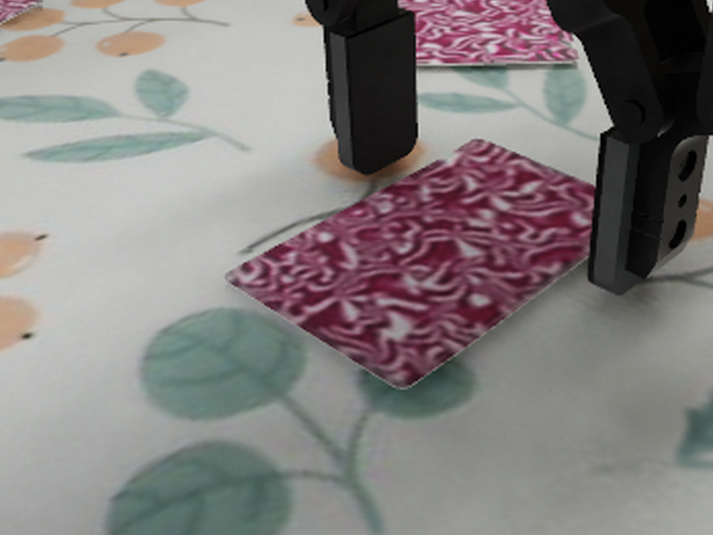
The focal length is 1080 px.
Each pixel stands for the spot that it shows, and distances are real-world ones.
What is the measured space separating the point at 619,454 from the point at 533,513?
0.071 feet

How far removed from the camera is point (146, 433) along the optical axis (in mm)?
204

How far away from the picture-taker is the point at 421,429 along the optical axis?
200 mm

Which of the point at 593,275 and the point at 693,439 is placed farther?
the point at 593,275

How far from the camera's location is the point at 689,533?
6.93 inches

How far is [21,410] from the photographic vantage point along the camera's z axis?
21.1 centimetres

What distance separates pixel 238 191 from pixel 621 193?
0.350ft

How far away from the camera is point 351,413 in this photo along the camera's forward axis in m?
0.205

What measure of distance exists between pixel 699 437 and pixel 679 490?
0.57 inches

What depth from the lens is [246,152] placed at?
29.3 centimetres

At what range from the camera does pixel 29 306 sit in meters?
0.240

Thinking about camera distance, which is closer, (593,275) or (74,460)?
(74,460)

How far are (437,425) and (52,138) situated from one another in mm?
158

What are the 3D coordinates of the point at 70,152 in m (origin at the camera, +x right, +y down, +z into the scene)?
(-0.077, -0.031, 0.298)

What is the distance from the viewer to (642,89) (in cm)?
19.2

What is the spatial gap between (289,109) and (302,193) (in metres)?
0.048

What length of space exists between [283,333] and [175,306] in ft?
0.087

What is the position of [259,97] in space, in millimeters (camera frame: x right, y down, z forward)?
(-29, -50, 321)

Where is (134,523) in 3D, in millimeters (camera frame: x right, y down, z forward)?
(-38, 43, 186)

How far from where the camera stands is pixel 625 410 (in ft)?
0.660
